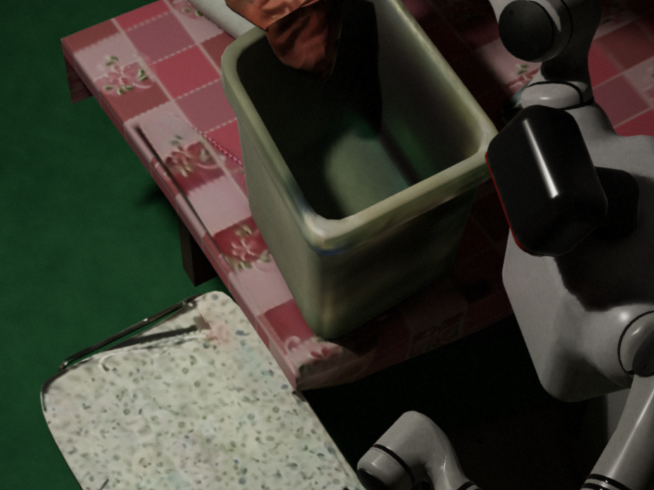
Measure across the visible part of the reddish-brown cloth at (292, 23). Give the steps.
True span ≈ 13.8 cm
Edge pixels: (240, 15), (340, 31)
Span in pixels = √((340 − 240)² + (31 − 15)²) = 101 px
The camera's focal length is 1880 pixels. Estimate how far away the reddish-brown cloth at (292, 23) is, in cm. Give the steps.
Distance from the camera = focal length × true span / span in pixels = 1880 × 13.8 / 101 = 256.9 cm
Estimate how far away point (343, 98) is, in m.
2.645
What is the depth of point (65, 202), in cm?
342.5
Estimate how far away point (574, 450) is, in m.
2.859
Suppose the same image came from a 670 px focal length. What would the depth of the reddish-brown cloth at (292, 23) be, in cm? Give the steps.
Distance from the camera = focal length × true span / span in pixels = 670 × 13.8 / 101 = 91.5 cm
